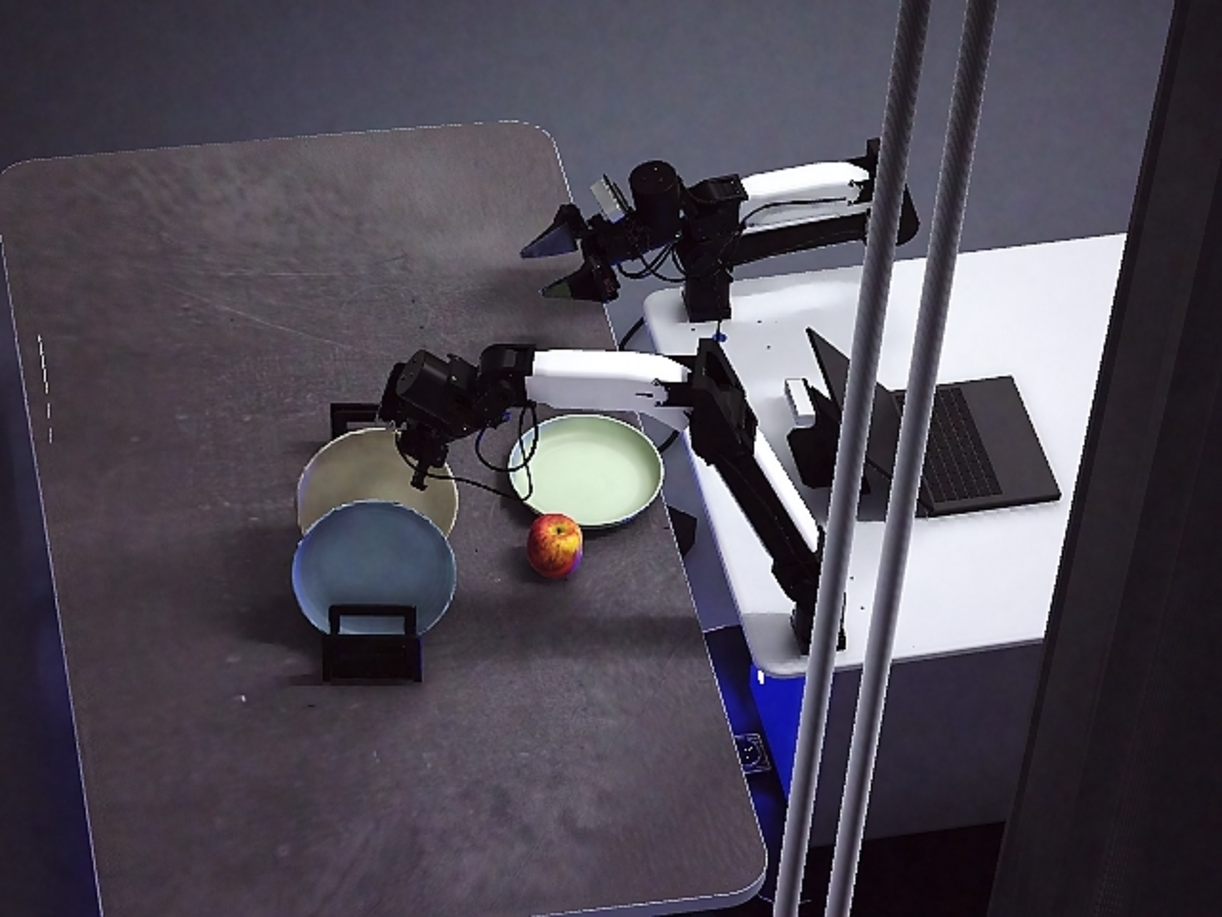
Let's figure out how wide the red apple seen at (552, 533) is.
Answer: 0.07 metres
